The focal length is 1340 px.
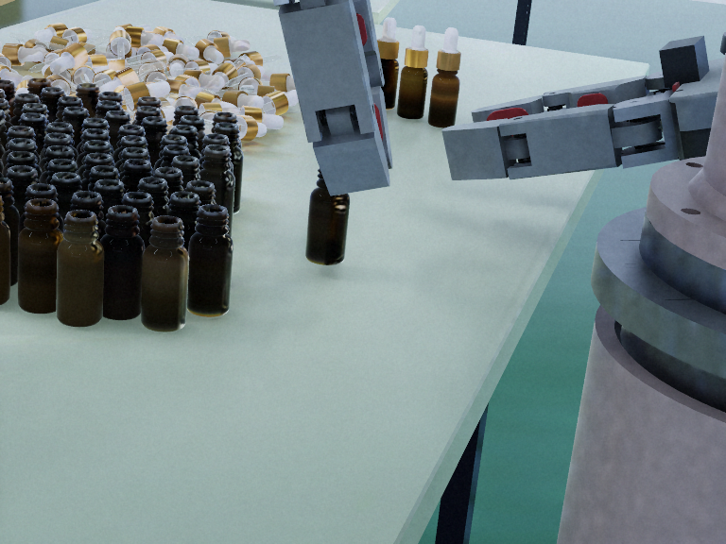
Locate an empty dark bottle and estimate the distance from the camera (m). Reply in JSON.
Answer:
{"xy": [325, 243], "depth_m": 0.783}

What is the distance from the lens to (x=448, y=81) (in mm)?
1125

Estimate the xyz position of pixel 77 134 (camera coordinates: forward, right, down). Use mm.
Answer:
(866, -185, -89)

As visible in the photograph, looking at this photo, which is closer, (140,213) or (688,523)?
(688,523)

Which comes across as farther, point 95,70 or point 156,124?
point 95,70

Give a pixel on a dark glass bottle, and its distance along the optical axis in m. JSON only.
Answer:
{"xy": [166, 253], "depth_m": 0.683}

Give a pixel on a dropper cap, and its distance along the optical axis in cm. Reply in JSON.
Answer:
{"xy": [449, 51], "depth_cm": 112.0}

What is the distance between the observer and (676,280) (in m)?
0.441

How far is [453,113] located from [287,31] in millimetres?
464

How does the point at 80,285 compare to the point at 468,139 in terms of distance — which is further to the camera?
the point at 468,139

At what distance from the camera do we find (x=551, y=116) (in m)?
0.838

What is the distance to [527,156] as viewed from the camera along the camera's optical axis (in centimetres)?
85.9

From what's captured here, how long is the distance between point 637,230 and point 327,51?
0.823 feet

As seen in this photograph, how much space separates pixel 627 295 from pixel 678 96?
384 mm

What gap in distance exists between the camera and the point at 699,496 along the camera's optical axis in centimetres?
43.3

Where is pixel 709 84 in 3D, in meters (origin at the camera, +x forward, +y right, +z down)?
(0.814, 0.210, -0.114)

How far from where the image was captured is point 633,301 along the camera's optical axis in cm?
43.8

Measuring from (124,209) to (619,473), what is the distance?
13.25 inches

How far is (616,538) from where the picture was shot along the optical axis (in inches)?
18.24

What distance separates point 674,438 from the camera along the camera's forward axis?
1.427ft
